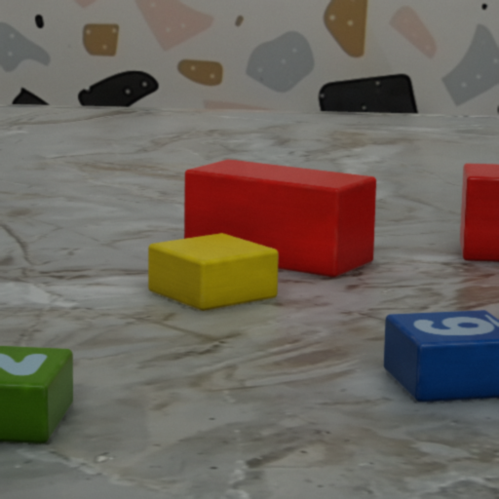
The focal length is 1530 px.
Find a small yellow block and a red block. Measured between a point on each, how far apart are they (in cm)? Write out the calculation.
Small yellow block: pixel (252, 268), depth ≈ 45.3 cm
Red block: pixel (306, 215), depth ≈ 48.7 cm
Difference across the image ≈ 2.4 cm
Depth difference = 48.7 − 45.3 = 3.4 cm
Total distance = √(difference across the image² + depth difference²) = √(2.4² + 3.4²) = 4.2 cm
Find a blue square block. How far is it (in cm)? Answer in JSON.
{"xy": [421, 361], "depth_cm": 36.5}
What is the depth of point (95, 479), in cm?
31.7
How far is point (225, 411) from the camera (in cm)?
36.0
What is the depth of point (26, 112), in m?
0.837
